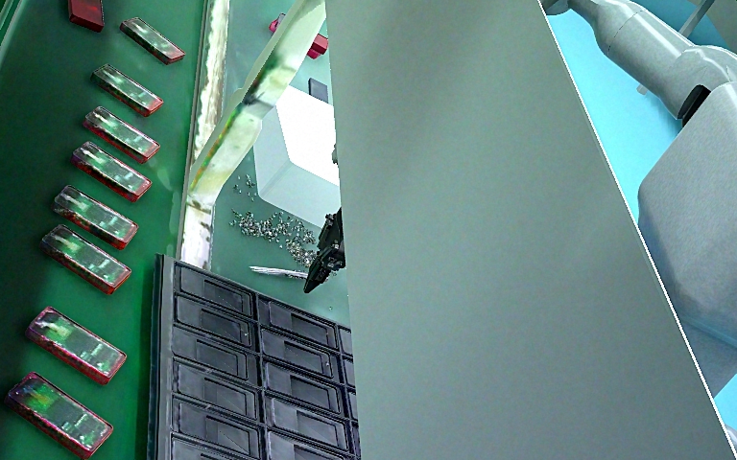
**Question:** Distance of the white post located at (290,38) from the lens?
**Answer:** ~184 cm.

**Question:** How far does the camera sit from pixel (246,178)?
**Answer:** ~214 cm.

**Question:** Please report the distance between the lens and the red phone located at (161,42).
**Answer:** ~239 cm.

**Question:** What is the depth separation between pixel (458,224) and pixel (102,18), the farther of the two?
**Answer:** ~130 cm.

**Question:** Check whether the distance from the camera to the black tray located at (164,431) exceeds 340 cm. Write 1 for yes and 0 for no.
**Answer:** 0

**Question:** Tell me if pixel (128,406) is beyond 100 cm from the camera. Write 1 for yes and 0 for no.
**Answer:** 1

**Question:** Is pixel (429,37) at a shallower depth than pixel (90,221)? Write 1 for yes and 0 for no.
**Answer:** 1

